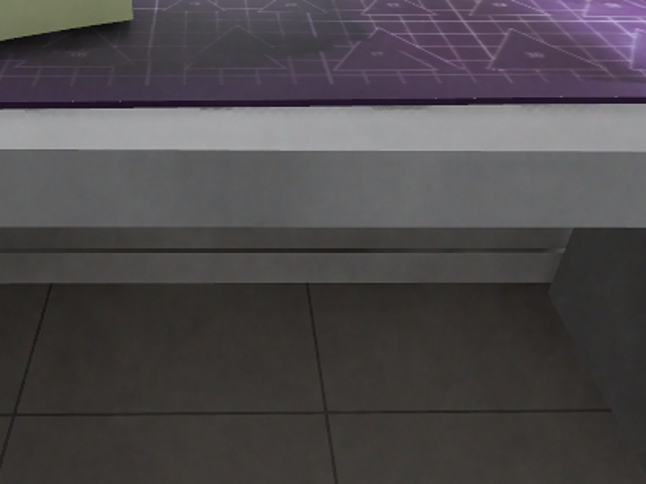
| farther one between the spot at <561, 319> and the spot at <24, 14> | the spot at <561, 319> |
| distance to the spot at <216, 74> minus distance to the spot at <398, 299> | -41 inches |
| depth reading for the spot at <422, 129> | 7 inches |
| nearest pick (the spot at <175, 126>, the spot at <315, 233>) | the spot at <175, 126> |
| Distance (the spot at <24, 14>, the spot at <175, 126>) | 3 inches |
